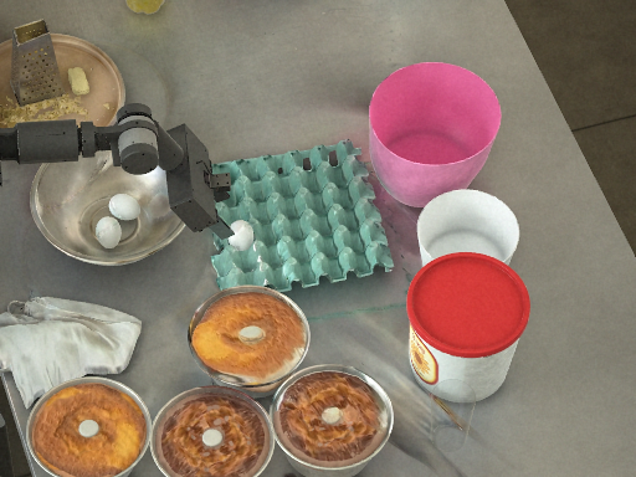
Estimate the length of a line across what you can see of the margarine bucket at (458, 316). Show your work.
Actual size: about 18.3 cm
Edge pixels: (407, 313), (521, 335)
Apparent size = sqrt((521 - 407)^2 + (335 - 313)^2) = 116 px
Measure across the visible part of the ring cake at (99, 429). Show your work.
Actual size: about 18.0 cm
Edge pixels: (32, 429), (146, 429)
Apparent size = 146 - 32 = 114 px
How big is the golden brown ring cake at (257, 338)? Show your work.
Actual size: about 18.3 cm
Edge pixels: (192, 338), (305, 338)
Apparent size = 305 - 192 = 113 px
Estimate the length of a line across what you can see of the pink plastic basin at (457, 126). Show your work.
Actual size: about 22.9 cm
Edge pixels: (369, 134), (496, 134)
Apparent size = 496 - 369 = 127 px
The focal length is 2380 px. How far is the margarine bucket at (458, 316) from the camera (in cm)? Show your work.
Depth = focal length * actual size / apparent size = 2380 * 18.3 / 116 = 375.5 cm
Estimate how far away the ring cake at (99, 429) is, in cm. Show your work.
Depth = focal length * actual size / apparent size = 2380 * 18.0 / 114 = 375.8 cm
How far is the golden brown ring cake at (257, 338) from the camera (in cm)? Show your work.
Depth = focal length * actual size / apparent size = 2380 * 18.3 / 113 = 385.4 cm
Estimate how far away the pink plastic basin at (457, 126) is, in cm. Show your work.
Depth = focal length * actual size / apparent size = 2380 * 22.9 / 127 = 429.1 cm
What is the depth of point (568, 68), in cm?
541.3
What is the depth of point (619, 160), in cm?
526.1
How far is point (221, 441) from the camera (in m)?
3.756
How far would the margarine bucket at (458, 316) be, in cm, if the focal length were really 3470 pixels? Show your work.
Depth = focal length * actual size / apparent size = 3470 * 18.3 / 116 = 547.4 cm
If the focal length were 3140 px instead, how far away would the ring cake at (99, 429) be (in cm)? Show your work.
Depth = focal length * actual size / apparent size = 3140 * 18.0 / 114 = 495.8 cm
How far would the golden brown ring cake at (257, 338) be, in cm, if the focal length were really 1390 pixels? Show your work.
Depth = focal length * actual size / apparent size = 1390 * 18.3 / 113 = 225.1 cm
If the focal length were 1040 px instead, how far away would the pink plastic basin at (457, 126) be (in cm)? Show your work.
Depth = focal length * actual size / apparent size = 1040 * 22.9 / 127 = 187.5 cm
